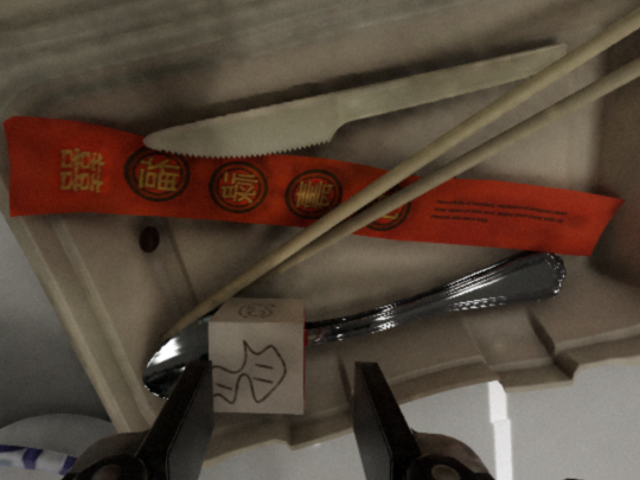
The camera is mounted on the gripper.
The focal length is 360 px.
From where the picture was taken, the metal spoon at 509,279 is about 15.7 centimeters away.
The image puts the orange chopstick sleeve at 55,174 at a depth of 10.3 centimeters.
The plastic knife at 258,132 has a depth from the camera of 11.9 centimeters.
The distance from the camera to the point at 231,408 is 11.7 centimeters.
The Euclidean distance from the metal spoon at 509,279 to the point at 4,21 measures 18.8 centimeters.
